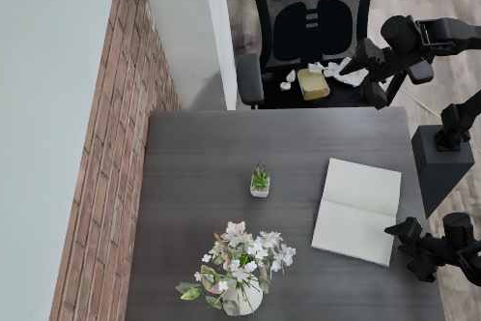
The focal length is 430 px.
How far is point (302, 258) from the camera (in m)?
1.19
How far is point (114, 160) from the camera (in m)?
1.10
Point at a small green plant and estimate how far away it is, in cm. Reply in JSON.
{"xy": [256, 190], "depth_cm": 123.9}
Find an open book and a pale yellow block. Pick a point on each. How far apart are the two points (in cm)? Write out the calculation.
Open book: pixel (365, 208), depth ≈ 122.8 cm
Pale yellow block: pixel (310, 88), depth ≈ 179.0 cm
Offset in the image plane ≈ 47.6 cm
Depth offset = 179.0 - 122.8 = 56.2 cm
Total distance = √(offset in the image plane² + depth offset²) = √(47.6² + 56.2²) = 73.6 cm
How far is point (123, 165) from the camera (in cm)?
116.3
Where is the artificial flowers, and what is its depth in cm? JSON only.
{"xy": [256, 262], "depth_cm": 90.7}
